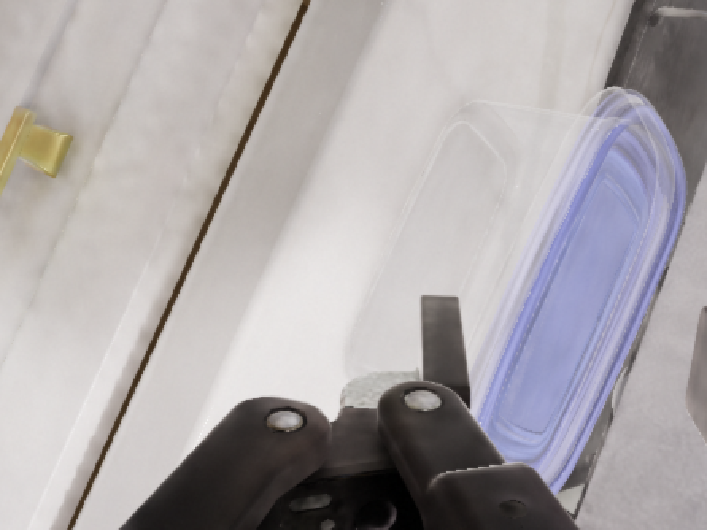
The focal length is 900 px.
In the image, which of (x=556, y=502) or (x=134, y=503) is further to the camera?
(x=134, y=503)

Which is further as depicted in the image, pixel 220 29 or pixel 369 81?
pixel 220 29

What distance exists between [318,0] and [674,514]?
0.900 ft

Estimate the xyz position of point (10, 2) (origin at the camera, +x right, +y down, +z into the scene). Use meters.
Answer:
(-0.169, -0.129, 0.442)

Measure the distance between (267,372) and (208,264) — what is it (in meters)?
0.04

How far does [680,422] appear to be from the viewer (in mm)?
410

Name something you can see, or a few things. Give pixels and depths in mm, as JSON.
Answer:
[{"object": "purple lunchbox lid", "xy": [561, 308], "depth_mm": 336}]

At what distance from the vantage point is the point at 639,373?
0.42 metres

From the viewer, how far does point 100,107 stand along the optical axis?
393 millimetres

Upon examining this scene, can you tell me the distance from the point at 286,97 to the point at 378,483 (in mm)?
225

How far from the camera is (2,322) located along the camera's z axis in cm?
39.0

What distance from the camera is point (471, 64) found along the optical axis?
14.09 inches

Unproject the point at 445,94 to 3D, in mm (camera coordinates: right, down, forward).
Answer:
(36, -67, 351)

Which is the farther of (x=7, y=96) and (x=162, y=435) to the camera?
(x=7, y=96)

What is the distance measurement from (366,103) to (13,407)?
0.19 meters

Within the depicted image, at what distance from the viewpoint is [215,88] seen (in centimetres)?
35.3

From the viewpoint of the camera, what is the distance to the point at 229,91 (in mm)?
352

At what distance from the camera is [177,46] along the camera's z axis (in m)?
0.37
